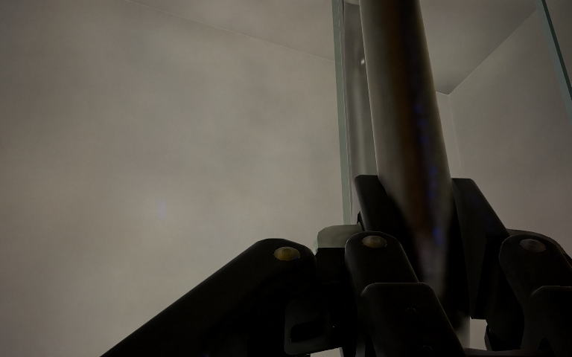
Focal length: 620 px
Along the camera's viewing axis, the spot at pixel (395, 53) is 176mm out.
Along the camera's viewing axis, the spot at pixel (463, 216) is 155mm out.
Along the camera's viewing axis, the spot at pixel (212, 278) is 113mm out.
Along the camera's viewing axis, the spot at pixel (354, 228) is 145mm out.
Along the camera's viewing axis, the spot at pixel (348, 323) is 127mm out.
